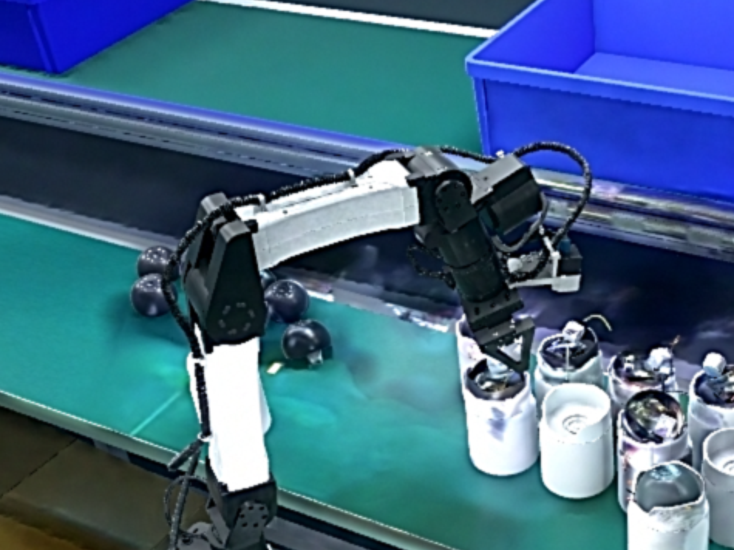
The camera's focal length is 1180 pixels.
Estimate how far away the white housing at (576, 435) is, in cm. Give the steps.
Physical size ≈ 14.3 cm
Edges: (576, 383), (576, 497)
Size in pixels = 497 - 383 = 114 px
Depth = focal length · physical size / size in pixels = 1180 · 14.3 / 114 = 148.0 cm
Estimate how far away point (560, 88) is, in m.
1.547
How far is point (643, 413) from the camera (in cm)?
140.8
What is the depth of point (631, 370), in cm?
148.6
